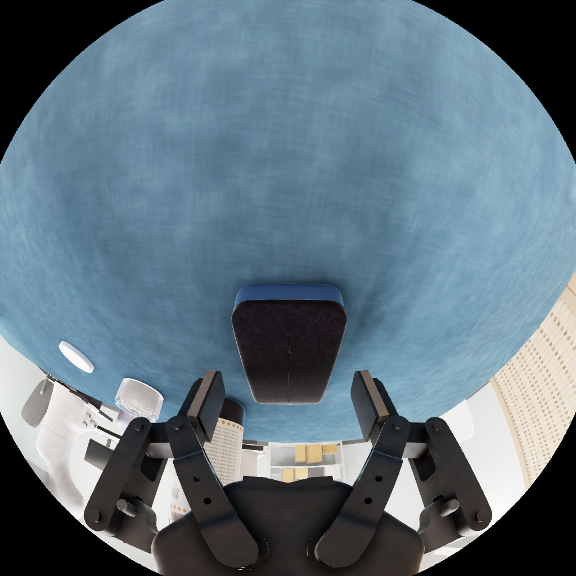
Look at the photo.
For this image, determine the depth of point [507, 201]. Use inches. 2.7
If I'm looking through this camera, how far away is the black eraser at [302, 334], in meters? 0.099
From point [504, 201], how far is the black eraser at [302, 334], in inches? 5.4
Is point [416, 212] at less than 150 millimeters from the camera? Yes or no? yes
